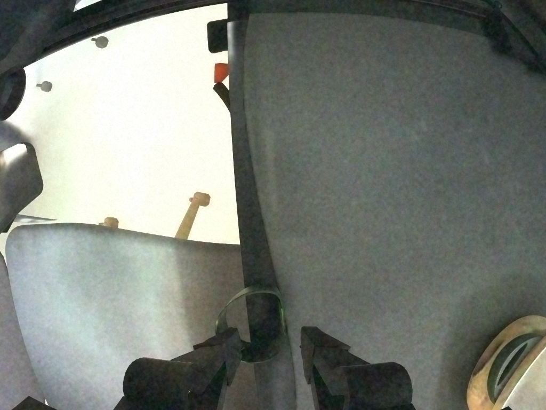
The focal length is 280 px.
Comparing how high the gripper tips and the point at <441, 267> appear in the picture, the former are lower.
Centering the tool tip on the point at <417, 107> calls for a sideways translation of 10 centimetres to the right.
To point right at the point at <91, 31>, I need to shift 14 centimetres to the left and 21 centimetres up.
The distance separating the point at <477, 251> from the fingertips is 15 centimetres.
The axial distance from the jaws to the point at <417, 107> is 2 centimetres.
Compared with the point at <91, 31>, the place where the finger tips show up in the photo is lower.
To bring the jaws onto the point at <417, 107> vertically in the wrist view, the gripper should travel 14 centimetres up.
